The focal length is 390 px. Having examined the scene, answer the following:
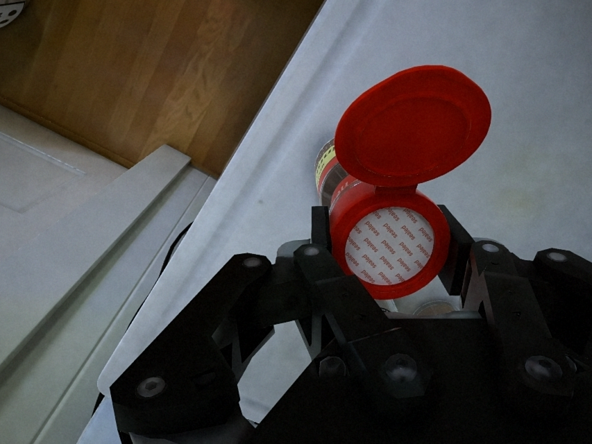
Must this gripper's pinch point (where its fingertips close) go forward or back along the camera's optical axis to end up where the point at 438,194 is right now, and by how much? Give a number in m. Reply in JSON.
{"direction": "forward", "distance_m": 0.086}

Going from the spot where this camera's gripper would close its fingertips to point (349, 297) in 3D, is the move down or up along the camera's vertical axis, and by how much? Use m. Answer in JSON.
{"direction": "down", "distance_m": 0.018}

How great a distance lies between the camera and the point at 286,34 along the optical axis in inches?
42.65

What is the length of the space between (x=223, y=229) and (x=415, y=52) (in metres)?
0.16

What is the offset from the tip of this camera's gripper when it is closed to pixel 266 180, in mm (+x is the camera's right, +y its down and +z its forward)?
(-53, -27, 79)

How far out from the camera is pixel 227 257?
0.27m

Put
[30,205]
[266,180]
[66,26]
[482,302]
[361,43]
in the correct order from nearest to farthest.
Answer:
1. [482,302]
2. [361,43]
3. [266,180]
4. [30,205]
5. [66,26]

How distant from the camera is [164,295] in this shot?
0.28 metres

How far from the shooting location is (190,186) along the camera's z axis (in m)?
1.08

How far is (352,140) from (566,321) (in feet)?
0.30

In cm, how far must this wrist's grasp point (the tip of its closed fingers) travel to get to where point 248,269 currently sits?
7.5

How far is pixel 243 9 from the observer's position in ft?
3.47

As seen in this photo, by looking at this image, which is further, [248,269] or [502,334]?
[248,269]

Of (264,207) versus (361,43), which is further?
(264,207)

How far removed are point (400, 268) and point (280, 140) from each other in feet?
0.42

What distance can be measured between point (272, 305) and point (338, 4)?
6.78 inches

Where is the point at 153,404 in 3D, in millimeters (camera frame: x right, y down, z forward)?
(-26, 34, 74)

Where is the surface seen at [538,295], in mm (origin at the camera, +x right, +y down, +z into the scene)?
(75, 23, 116)

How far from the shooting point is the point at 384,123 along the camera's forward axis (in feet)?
0.34

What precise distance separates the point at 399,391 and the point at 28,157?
1.18m

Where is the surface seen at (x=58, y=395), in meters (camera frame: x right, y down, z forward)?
(-0.254, 0.187, 0.434)

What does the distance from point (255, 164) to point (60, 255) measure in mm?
468

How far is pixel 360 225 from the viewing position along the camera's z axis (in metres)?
0.14

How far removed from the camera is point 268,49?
1.10 meters

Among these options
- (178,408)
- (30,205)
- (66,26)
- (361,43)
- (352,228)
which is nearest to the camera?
(178,408)

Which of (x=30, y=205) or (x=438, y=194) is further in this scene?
(x=30, y=205)

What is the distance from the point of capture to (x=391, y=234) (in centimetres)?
13.9
